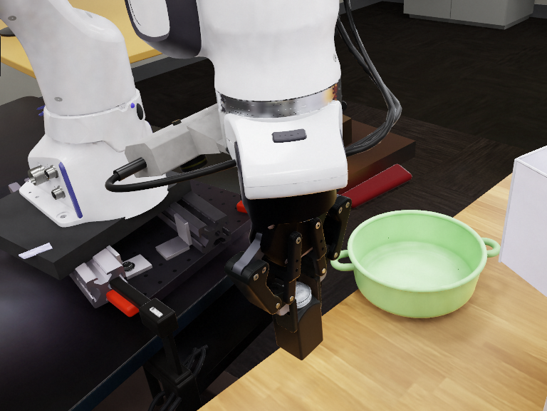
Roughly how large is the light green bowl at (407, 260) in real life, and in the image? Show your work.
Real size ≈ 15.5 cm
Opposite edges: (360, 224), (471, 296)
Size in pixels = √((471 − 360)² + (296 − 224)²) = 132 px
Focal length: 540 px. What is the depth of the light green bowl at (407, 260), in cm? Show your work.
Depth = focal length × real size ÷ size in pixels = 540 × 15.5 ÷ 132 = 63.4 cm
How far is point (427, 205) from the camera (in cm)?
211.9
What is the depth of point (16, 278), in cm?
73.2
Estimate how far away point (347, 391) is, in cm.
52.7
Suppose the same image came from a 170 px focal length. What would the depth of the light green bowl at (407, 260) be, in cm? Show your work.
Depth = focal length × real size ÷ size in pixels = 170 × 15.5 ÷ 132 = 20.0 cm
